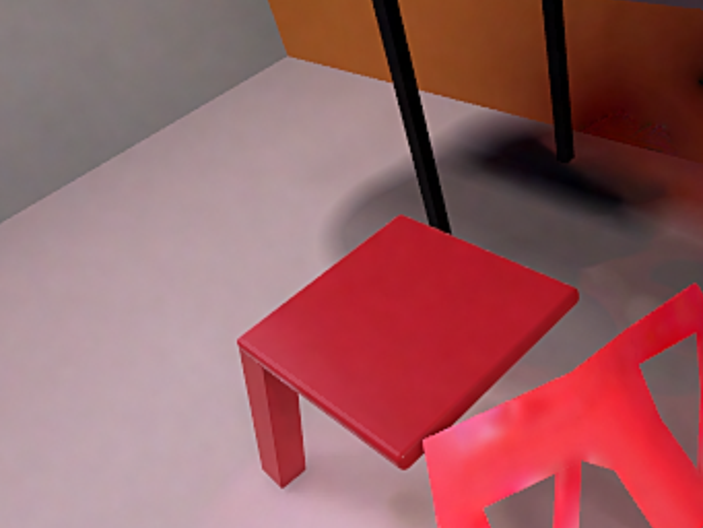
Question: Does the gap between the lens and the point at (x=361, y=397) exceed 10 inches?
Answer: yes

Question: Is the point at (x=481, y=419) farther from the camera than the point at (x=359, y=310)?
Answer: no

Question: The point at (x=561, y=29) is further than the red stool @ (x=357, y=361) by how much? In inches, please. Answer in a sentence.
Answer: Taking the red stool @ (x=357, y=361) as the reference, the point at (x=561, y=29) is farther away by 21.0 inches.

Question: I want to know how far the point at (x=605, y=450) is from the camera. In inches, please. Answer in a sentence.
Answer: Judging by eye, the point at (x=605, y=450) is 28.1 inches from the camera.

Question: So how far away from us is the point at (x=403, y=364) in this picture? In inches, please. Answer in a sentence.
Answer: The point at (x=403, y=364) is at a depth of 27.9 inches.

